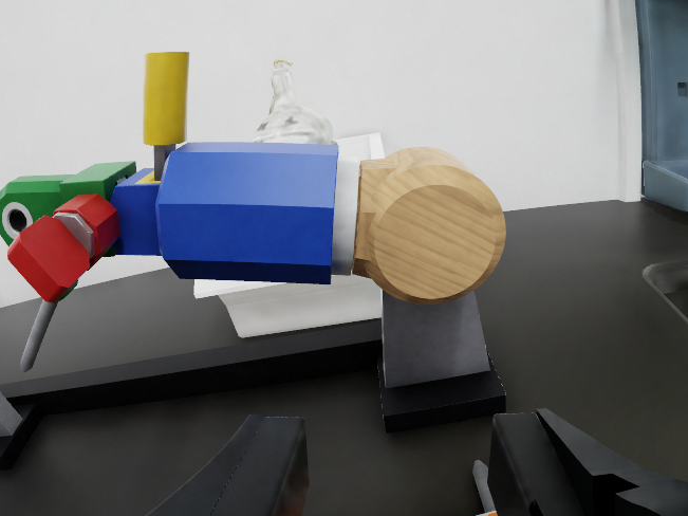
Query: How much should the hand move in the plane normal to the approach direction to point right at the red faceted block? Give it in mm. Number only. Count right and down as positive.
Result: (-114, -42)
Query: how much do we shift the wrist sideways to center the fingers on the rig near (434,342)
Give it in mm. Number only. Count right as positive.
Result: +24
Query: Based on this wrist cam shot, is the blue faceted cylinder near (208,185) left of where the TCP is now? True or false?
Result: true
Query: Work out how far the rig is from the camera's viewpoint. Give it in mm. Number only.
Result: 273
